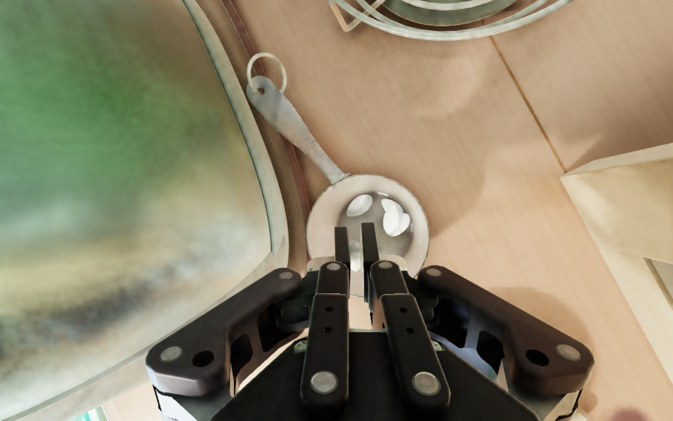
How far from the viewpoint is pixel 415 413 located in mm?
84

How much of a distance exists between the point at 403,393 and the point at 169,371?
6.2cm

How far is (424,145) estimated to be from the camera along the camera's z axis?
0.723 feet

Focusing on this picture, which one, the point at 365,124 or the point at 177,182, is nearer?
the point at 177,182

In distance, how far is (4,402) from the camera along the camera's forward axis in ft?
0.320

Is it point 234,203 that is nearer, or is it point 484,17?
point 234,203

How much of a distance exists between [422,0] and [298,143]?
0.353 feet

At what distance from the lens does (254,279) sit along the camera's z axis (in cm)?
19.1

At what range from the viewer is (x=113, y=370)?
0.401 feet

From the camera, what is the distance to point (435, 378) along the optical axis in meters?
0.088

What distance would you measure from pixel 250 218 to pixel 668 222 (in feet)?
0.592

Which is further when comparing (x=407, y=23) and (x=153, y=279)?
(x=407, y=23)

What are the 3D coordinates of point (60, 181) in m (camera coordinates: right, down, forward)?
(-0.085, -0.009, 0.108)

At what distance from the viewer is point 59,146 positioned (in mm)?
111

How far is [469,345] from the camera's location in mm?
125

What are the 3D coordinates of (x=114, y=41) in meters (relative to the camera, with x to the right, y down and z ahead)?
(-0.092, -0.070, 0.146)

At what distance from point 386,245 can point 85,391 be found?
0.542ft

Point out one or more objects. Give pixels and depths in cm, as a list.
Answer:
- wire spice jar carousel [457, 15]: 20.5 cm
- seed [393, 212]: 21.8 cm
